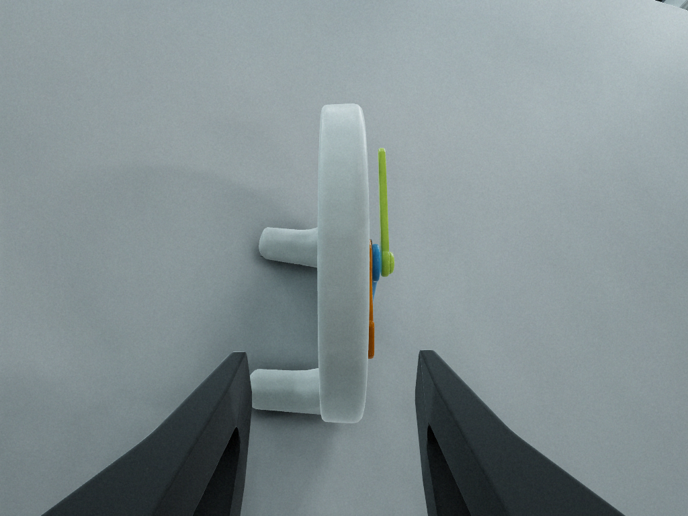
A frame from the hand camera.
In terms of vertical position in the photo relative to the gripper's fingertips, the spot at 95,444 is further down.
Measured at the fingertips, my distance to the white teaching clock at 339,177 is 1.7 inches.
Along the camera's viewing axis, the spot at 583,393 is 8.7 inches out.
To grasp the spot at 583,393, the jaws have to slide right.
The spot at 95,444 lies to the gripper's left.
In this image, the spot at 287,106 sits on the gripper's left.
